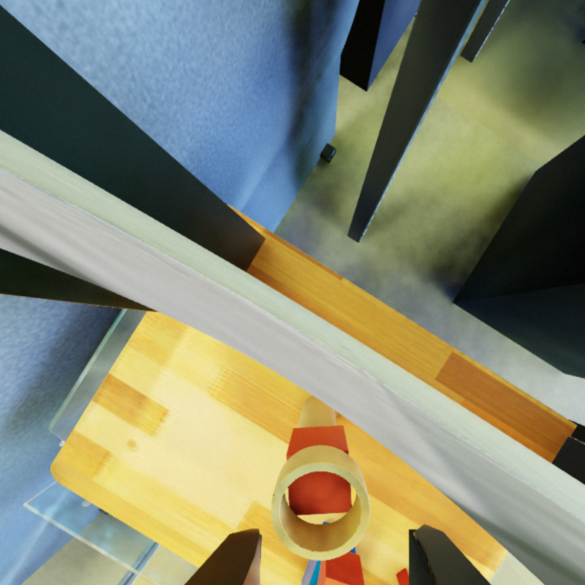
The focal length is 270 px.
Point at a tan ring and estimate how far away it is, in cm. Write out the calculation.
Pixel: (347, 528)
Endpoints: (271, 503), (368, 503)
Span in the image = 368 - 271 = 97 px
Physical span ~ 4.0 cm
Depth = focal length * physical span / span in the image = 270 * 4.0 / 97 = 11.1 cm
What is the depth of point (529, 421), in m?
0.246
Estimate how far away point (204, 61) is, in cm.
23.6
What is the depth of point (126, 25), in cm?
17.8
